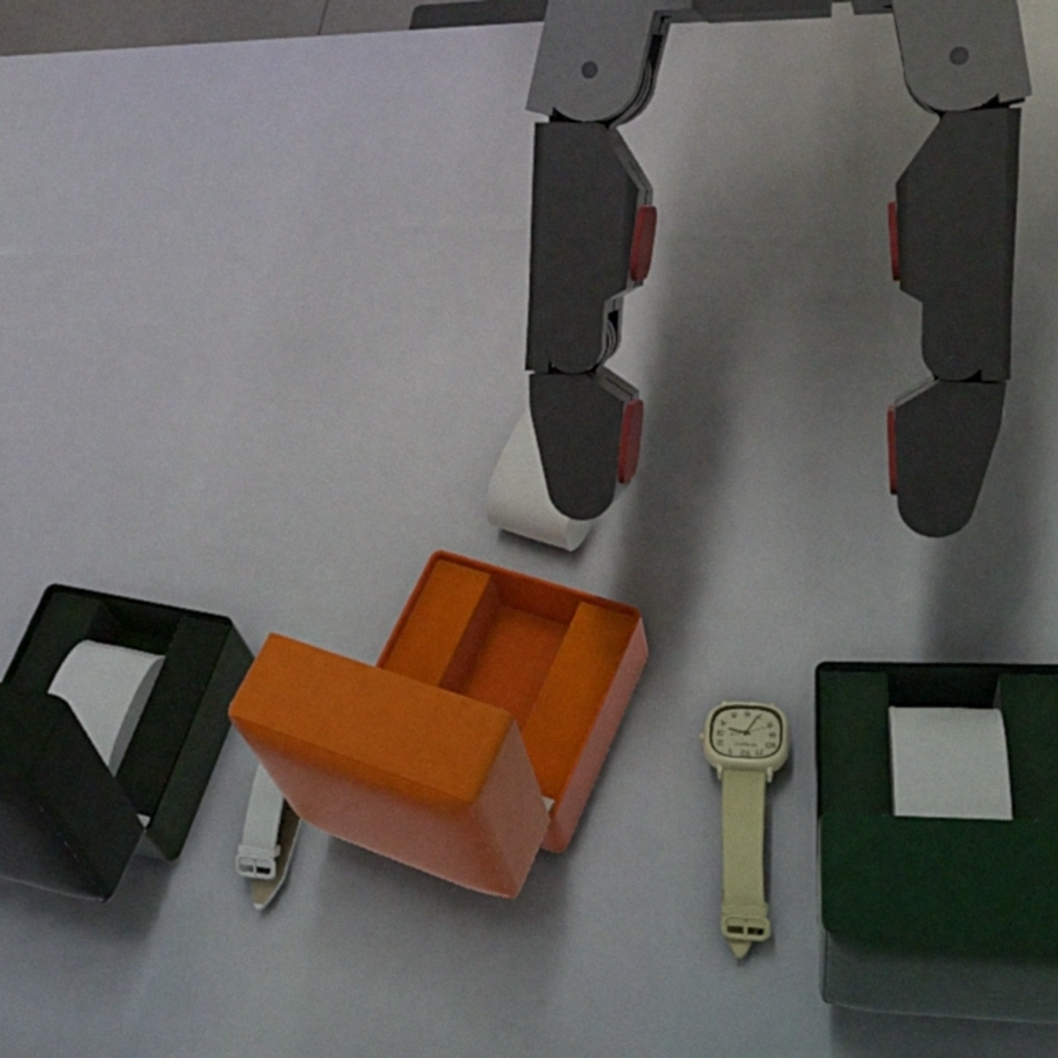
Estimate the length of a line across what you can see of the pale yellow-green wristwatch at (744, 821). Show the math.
True size ~ 10.5 cm
Endpoints: (744, 702), (744, 954)
Size in pixels = 954 - 702 = 252 px
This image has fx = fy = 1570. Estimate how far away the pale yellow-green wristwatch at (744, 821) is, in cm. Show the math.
Distance = focal length * true size / size in pixels = 1570 * 10.5 / 252 = 65.4 cm
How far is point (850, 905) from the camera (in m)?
0.490
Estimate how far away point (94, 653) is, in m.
0.722
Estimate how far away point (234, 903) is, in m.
0.685
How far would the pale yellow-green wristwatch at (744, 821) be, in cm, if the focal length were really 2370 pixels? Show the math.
Distance = focal length * true size / size in pixels = 2370 * 10.5 / 252 = 98.8 cm
